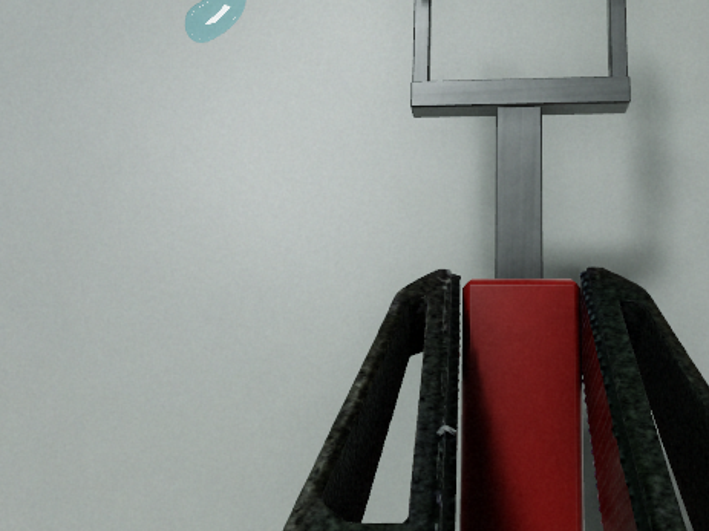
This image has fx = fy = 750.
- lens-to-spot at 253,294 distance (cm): 18
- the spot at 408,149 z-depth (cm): 18
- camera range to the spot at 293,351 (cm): 18
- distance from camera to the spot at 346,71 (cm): 19
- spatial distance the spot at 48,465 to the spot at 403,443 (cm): 9
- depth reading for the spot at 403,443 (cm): 17
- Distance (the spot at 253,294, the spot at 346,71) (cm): 6
